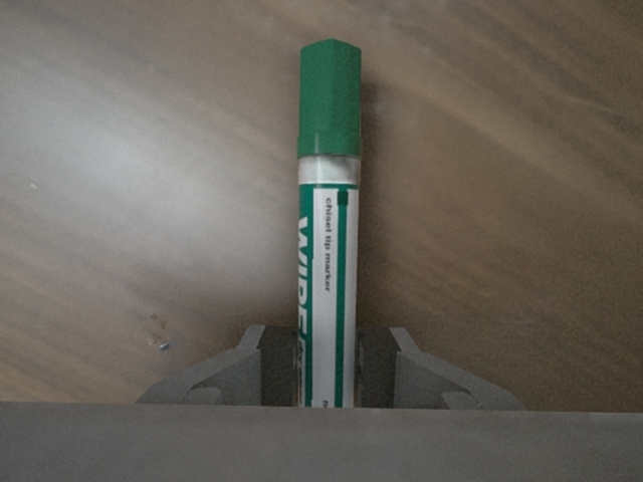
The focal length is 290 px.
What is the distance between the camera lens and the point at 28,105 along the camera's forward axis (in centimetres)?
9.4

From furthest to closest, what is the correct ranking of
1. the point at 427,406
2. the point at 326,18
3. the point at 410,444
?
the point at 326,18 → the point at 427,406 → the point at 410,444

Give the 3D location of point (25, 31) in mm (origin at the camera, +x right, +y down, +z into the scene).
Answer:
(-92, -65, 90)

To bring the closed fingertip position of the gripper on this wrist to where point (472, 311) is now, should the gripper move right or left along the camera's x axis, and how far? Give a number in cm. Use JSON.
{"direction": "right", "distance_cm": 5.1}

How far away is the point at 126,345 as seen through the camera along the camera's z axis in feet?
0.346

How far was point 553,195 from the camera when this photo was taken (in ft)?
0.309

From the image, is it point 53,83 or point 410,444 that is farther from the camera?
point 53,83

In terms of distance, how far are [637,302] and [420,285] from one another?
0.243 ft

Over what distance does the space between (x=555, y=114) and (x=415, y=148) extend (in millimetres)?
44

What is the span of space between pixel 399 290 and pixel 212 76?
0.093 metres

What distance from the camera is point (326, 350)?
7.7cm

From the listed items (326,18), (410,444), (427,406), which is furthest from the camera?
(326,18)

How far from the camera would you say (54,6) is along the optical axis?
0.089 meters

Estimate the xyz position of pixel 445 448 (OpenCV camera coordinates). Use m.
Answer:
(0.014, 0.023, 0.032)

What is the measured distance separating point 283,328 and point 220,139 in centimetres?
6.3

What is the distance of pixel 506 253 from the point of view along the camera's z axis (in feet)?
0.320

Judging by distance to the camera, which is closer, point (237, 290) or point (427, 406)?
point (427, 406)

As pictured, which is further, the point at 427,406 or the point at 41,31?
the point at 41,31

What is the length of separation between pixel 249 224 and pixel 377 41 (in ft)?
0.229

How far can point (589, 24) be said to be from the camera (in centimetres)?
8.7

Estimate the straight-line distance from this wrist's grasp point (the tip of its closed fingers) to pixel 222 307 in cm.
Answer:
3.9

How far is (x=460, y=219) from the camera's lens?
0.096 meters

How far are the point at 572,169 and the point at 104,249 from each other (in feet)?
0.517

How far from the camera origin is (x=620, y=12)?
8.6 centimetres

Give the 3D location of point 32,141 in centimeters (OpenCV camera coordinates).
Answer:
(-9.5, -3.3, 9.5)

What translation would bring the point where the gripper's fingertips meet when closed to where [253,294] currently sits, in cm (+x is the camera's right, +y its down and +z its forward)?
(-2.5, -1.5, 0.9)
